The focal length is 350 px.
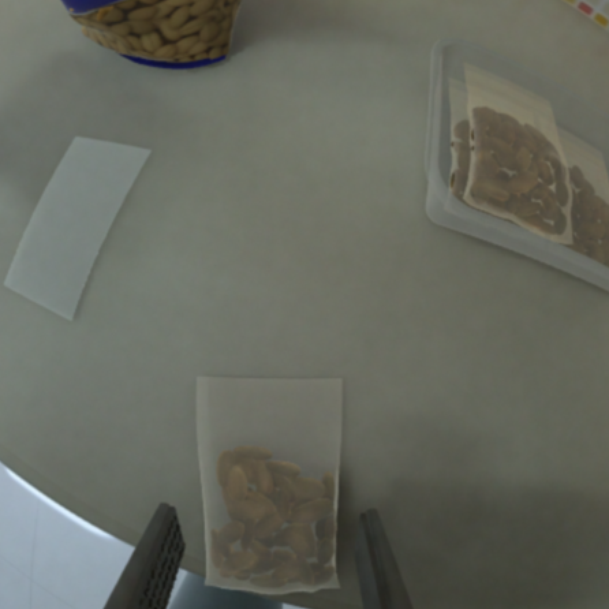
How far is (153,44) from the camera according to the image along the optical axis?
15.1 centimetres

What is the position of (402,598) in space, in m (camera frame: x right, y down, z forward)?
(0.028, 0.080, 0.071)

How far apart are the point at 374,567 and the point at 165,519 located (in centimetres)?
7.2

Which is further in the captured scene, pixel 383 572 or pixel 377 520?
pixel 377 520

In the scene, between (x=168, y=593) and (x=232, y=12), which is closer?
(x=168, y=593)

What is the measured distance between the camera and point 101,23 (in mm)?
130

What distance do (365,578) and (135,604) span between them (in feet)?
0.239

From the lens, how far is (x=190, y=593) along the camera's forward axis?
36.0cm

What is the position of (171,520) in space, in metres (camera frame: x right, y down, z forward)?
(-0.047, 0.077, 0.103)

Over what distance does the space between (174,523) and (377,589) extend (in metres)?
0.074

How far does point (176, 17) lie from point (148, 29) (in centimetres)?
1.8

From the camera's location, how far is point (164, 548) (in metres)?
0.091

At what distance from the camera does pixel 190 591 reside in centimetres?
36.4

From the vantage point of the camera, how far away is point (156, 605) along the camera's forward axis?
76 mm

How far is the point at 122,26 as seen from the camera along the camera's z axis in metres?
0.136

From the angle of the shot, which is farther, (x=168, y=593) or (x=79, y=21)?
(x=79, y=21)

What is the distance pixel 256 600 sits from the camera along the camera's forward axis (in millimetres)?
370

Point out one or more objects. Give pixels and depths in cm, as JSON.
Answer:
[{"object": "flat white rectangle", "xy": [77, 190], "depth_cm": 15.7}]
